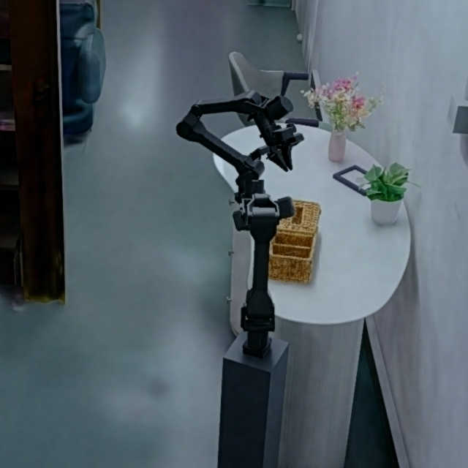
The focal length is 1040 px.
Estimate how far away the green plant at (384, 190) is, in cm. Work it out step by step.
Physical size ≈ 17.8 cm
Edges: (370, 210), (403, 166)
Size in the image = √((403 − 370)² + (210 − 166)²) = 55 px
Distance from the camera = focal length × physical size ÷ size in the image = 1040 × 17.8 ÷ 55 = 336.6 cm
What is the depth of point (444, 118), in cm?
303.6
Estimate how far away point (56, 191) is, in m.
3.949
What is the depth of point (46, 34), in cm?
362.6
